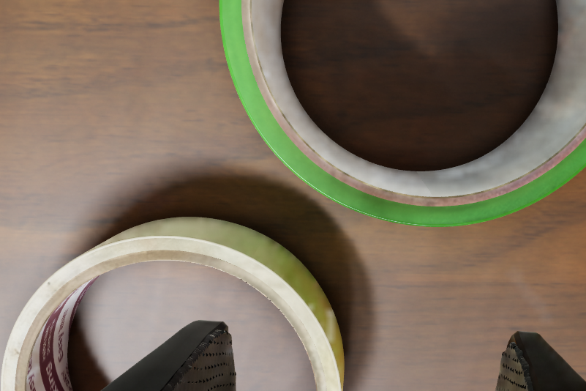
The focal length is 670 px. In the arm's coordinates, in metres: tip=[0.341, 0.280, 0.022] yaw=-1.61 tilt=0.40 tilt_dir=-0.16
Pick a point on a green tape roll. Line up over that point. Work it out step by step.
Green tape roll: pixel (569, 139)
Where the gripper would land: (365, 219)
Error right in the image ≈ 0.043 m
Error up in the image ≈ 0.028 m
Image right, in the arm's axes = (cos(yaw), sin(yaw)) = (cos(-1.61), sin(-1.61)) = (-0.039, -0.999)
Image up, in the arm's axes = (-sin(yaw), cos(yaw)) = (0.999, -0.039)
Move = error right × image right + error up × image up = 0.043 × (-0.039, -0.999) + 0.028 × (0.999, -0.039) = (0.026, -0.044) m
Goal = tip + move = (0.341, 0.280) + (0.026, -0.044) = (0.367, 0.236) m
Distance to move = √(0.026² + (-0.044)²) = 0.051 m
Lined up to begin with (within 0.02 m)? 0.051 ≥ 0.02, so no
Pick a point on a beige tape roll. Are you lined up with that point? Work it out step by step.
Beige tape roll: pixel (275, 270)
Where the gripper would land: (365, 219)
Error right in the image ≈ -0.023 m
Error up in the image ≈ -0.009 m
Image right, in the arm's axes = (cos(yaw), sin(yaw)) = (cos(-1.61), sin(-1.61)) = (-0.039, -0.999)
Image up, in the arm's axes = (-sin(yaw), cos(yaw)) = (0.999, -0.039)
Move = error right × image right + error up × image up = -0.023 × (-0.039, -0.999) + (-0.009) × (0.999, -0.039) = (-0.008, 0.023) m
Goal = tip + move = (0.341, 0.280) + (-0.008, 0.023) = (0.333, 0.303) m
Distance to move = √((-0.008)² + 0.023²) = 0.024 m
Lined up (within 0.02 m)? 0.024 ≥ 0.02, so no
